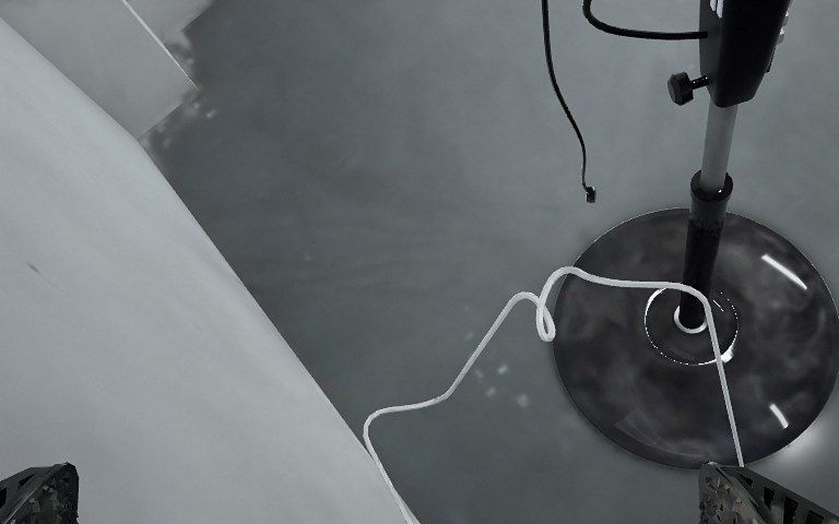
- Sideways adjustment for pixel (131, 480) (meters)? Tell me briefly.
- 0.166 metres left, roughly.
- How far ahead of your fingertips is pixel (131, 480), counting only the way the gripper faces (meters)? Answer in a sentence.
- It's 0.220 metres.
- distance gripper fingertips→pixel (65, 453) (meters)? Answer in a sentence.
- It measures 0.358 metres.
